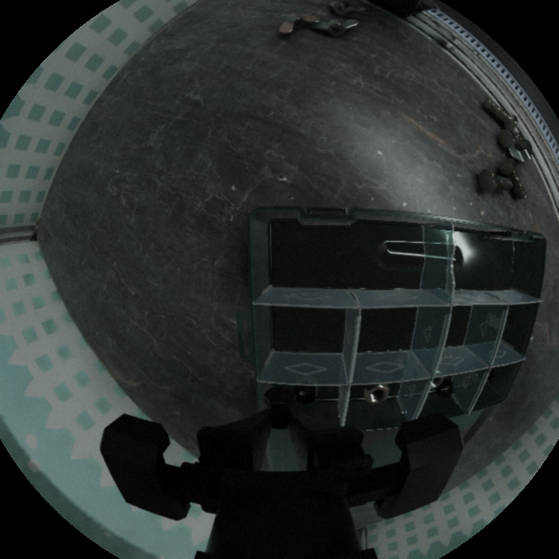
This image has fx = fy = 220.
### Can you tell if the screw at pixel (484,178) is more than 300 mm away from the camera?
no

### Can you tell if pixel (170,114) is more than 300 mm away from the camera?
no

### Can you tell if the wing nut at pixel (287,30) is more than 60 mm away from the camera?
yes

